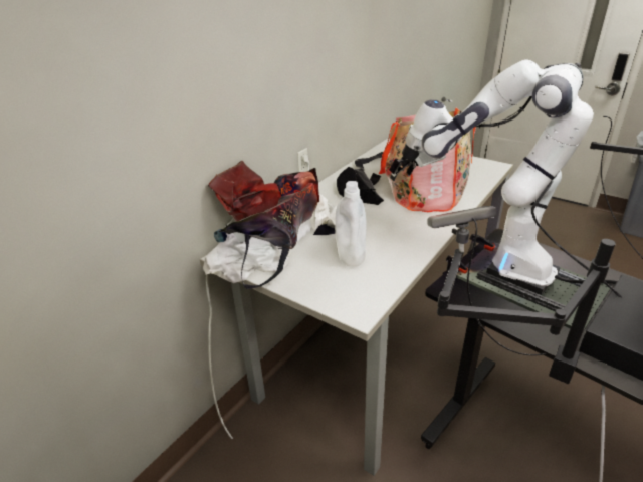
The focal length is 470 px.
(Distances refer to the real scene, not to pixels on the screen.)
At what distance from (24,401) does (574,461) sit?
7.120ft

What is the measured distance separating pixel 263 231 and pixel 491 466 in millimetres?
1458

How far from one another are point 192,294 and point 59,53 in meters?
0.98

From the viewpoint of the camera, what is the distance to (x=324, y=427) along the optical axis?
2.27 meters

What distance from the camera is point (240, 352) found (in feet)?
7.50

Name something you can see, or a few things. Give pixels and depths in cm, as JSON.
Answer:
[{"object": "dark red bag", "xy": [287, 224], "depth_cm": 170.1}, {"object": "translucent white jug", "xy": [348, 214], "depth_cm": 168.3}]

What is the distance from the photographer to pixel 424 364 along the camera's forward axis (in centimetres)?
258.2

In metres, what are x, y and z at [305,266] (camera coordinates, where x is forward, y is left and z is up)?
(1.797, 0.059, -0.097)

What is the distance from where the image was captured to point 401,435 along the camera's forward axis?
222.0cm

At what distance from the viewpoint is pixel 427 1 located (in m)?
2.79

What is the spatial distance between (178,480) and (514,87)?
2.03 meters

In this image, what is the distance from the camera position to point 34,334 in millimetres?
1388

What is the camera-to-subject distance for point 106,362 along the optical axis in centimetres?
163.6

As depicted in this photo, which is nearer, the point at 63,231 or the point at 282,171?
the point at 63,231

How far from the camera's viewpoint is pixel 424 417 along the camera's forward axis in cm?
229.9

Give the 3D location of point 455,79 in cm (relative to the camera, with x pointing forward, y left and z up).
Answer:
(353.5, -100.1, 120.4)

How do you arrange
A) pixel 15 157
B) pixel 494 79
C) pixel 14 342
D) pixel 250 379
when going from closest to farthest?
pixel 15 157
pixel 14 342
pixel 494 79
pixel 250 379

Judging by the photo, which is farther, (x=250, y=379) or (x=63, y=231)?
(x=250, y=379)
